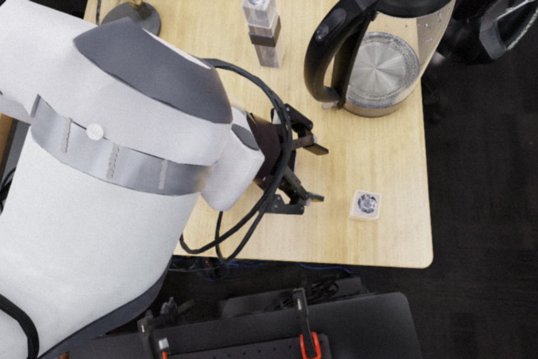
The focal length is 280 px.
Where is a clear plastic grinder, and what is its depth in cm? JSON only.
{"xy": [258, 27], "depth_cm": 47.2}
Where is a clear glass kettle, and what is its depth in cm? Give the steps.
Position in the image: (366, 49)
Opposite edges: (304, 58), (430, 58)
Size in the image = 430 - 304 = 126 px
Actual size: about 18.2 cm
Distance = focal length * actual size / size in the image = 280 * 18.2 / 126 = 40.4 cm
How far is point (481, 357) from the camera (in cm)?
108.8
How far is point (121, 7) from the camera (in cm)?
65.2
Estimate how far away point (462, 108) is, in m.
1.317
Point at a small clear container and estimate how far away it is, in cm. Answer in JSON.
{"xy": [368, 211], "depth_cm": 41.5}
